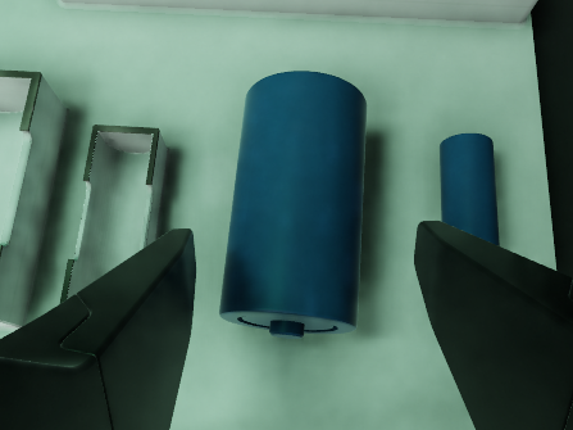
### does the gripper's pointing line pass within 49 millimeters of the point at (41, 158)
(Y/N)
N.

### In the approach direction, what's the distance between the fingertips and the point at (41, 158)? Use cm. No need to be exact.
4 centimeters.

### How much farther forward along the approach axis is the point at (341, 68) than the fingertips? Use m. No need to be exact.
0.07 meters.

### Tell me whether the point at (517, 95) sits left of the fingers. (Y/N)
N.

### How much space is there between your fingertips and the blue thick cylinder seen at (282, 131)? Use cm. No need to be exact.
3 centimeters.

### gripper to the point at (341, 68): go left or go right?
Right.

